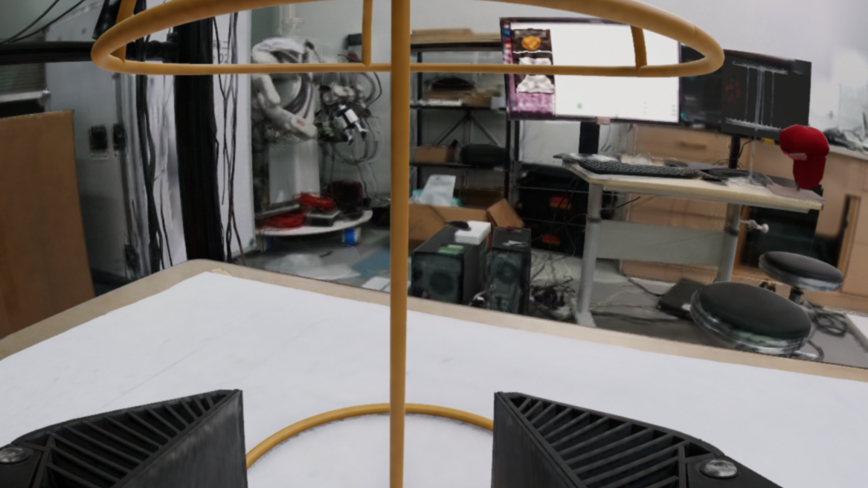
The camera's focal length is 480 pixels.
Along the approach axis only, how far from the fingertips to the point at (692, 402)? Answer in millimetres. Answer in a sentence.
Depth-wise, along the approach, the point at (692, 402) lies in front of the fingers by 152 mm.
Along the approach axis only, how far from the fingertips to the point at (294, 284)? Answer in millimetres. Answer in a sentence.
Depth-wise, along the approach, the point at (294, 284) lies in front of the fingers by 408 mm.
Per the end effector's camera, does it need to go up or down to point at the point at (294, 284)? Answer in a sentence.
In this camera frame, the fingers aim at the point at (294, 284) once they move up.
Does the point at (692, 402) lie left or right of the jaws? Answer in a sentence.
Measured against the claw, the point at (692, 402) lies right.
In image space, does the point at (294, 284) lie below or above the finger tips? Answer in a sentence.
The point at (294, 284) appears above the finger tips in the picture.
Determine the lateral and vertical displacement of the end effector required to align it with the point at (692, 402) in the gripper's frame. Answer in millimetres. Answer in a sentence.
Aligning the claw with the point at (692, 402) in gripper coordinates takes 181 mm right and 46 mm down.
